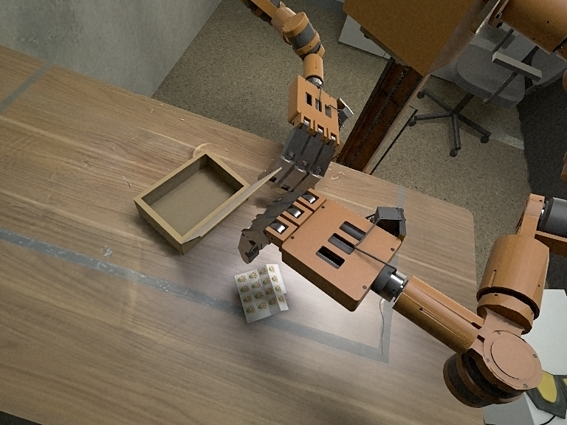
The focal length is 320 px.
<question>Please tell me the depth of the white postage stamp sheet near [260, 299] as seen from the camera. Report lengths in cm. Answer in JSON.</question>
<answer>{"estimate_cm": 65.5}</answer>
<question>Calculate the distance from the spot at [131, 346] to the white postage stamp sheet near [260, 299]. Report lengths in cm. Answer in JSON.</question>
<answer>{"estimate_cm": 25.2}</answer>
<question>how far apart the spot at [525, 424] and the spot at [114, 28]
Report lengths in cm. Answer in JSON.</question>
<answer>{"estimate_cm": 243.0}</answer>
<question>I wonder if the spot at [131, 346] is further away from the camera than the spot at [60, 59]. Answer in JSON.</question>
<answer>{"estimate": false}</answer>
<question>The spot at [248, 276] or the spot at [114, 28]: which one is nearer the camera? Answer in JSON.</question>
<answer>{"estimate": "spot at [248, 276]"}</answer>
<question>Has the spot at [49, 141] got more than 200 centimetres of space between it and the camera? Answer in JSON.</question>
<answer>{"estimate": false}</answer>
